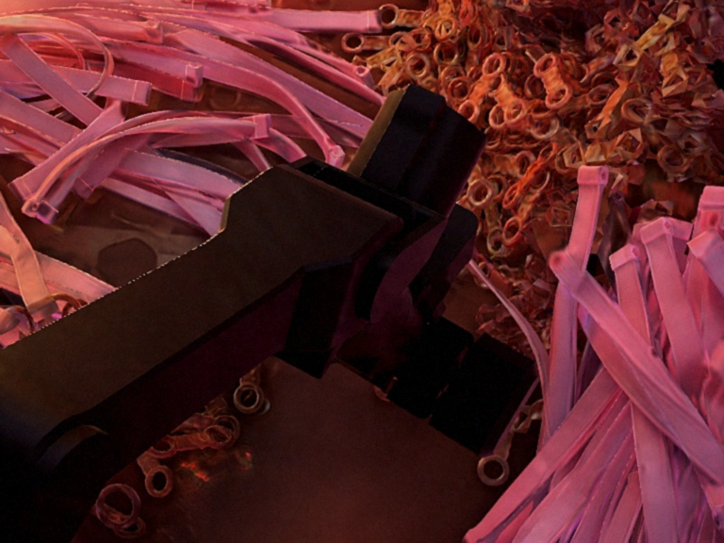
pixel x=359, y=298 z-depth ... 41.0 cm
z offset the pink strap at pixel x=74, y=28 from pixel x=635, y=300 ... 16.9 cm
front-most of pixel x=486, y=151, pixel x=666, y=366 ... pixel x=666, y=366
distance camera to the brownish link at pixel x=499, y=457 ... 64.8 cm
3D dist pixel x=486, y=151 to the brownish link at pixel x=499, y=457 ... 22.6 cm
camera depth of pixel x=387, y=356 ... 53.3 cm
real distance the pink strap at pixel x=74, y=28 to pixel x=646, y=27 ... 42.3 cm
